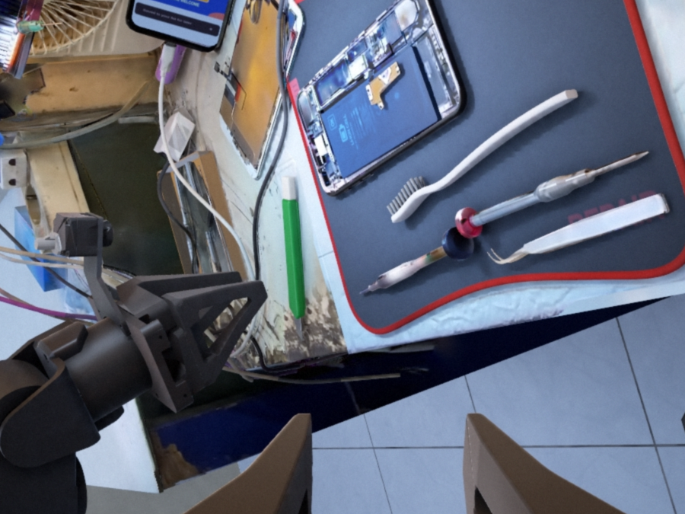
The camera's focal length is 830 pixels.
* **distance from camera to the opened phone at (424, 87):** 47.0 cm.
* **the blue capped screwdriver at (453, 249) range from camera:** 46.0 cm.
* **farther one between the detached phone screen at (243, 117) and the white toothbrush at (483, 152):** The detached phone screen.
* **distance from camera to point (192, 422):** 77.2 cm.
